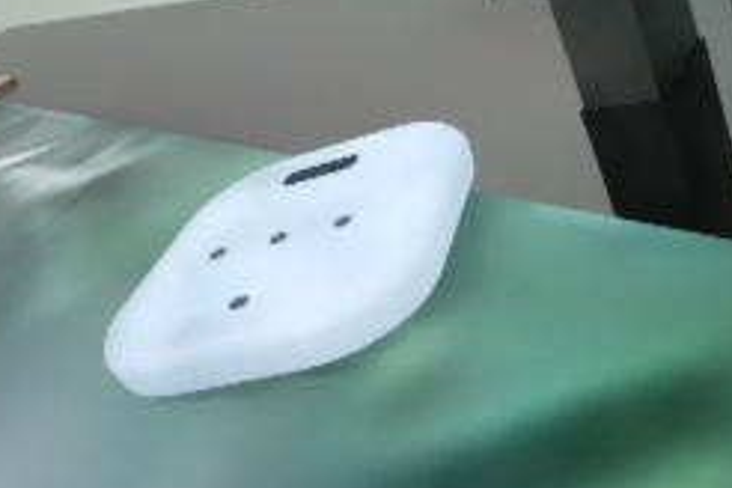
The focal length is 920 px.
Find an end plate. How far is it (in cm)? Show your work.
Location: (305, 236)
Opposite edges: (107, 327), (460, 209)
Apparent size = sqrt((460 - 107)^2 + (327 - 209)^2) = 372 px
Real size ≈ 3.4 cm
Depth = focal length * real size / apparent size = 920 * 3.4 / 372 = 8.4 cm
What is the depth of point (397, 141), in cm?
9.4
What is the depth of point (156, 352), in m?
0.076
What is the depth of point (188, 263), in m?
0.088
